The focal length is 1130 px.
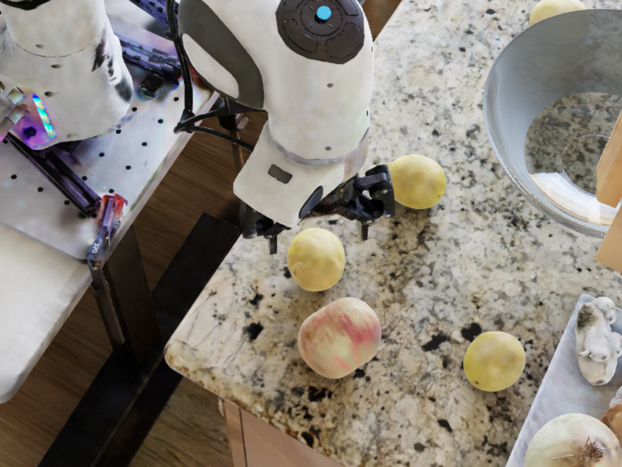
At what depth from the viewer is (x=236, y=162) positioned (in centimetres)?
158.2

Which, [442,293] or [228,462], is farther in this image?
[228,462]

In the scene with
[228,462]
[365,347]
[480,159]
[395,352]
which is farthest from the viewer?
[228,462]

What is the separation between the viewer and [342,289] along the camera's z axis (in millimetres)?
1209

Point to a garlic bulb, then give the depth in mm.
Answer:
(595,330), 1134 mm

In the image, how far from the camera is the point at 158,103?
4.689 feet

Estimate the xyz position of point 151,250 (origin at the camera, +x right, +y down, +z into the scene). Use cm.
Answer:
(-31.7, 3.5, 226.0)

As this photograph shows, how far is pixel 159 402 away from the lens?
2.106 meters

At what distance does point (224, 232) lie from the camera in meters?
2.155

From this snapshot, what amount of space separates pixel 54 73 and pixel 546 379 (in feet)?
2.078

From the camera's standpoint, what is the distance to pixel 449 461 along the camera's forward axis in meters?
1.120

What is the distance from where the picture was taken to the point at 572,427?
1042mm

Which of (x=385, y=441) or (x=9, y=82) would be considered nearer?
(x=385, y=441)

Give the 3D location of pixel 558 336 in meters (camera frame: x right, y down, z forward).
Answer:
(0.259, 0.107, 1.187)

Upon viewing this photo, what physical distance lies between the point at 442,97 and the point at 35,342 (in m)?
0.549

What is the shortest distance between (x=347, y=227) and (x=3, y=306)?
0.409 m

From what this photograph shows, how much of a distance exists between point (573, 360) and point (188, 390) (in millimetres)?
1096

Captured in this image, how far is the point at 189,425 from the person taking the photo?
2.086 m

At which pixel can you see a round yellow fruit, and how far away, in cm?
(500, 362), 111.5 cm
